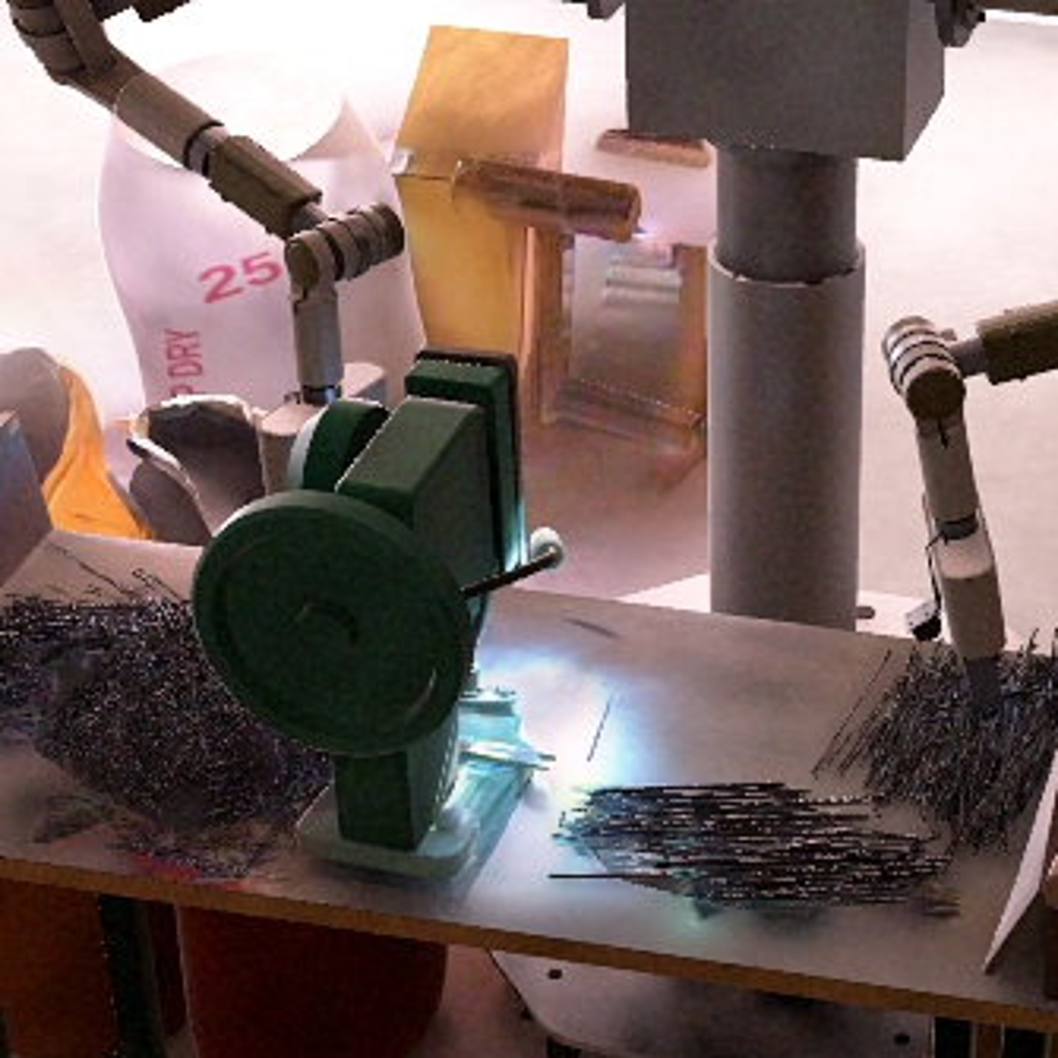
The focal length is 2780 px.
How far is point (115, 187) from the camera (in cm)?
383.2
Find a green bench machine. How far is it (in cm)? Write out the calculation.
Position in the image: (307, 639)
Endpoints: (362, 884), (385, 409)
Apparent size = √((385 - 362)² + (884 - 409)²) = 476 px
Physical size ≈ 38.3 cm
Distance = focal length · physical size / apparent size = 2780 · 38.3 / 476 = 223.7 cm
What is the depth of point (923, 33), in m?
2.556
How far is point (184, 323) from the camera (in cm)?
389.1
